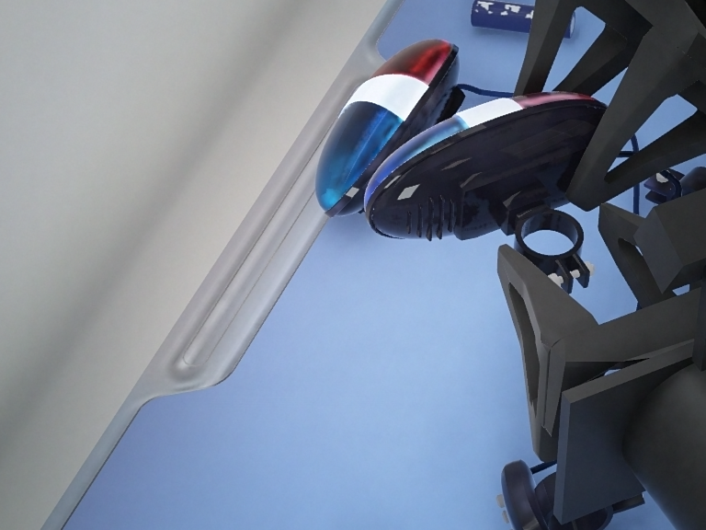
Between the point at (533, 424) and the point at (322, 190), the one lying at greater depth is the point at (322, 190).
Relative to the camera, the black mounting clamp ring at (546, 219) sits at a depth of 91.1 cm.
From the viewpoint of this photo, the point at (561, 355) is 81.9 cm away.
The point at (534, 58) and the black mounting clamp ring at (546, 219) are 7.1 cm apart.
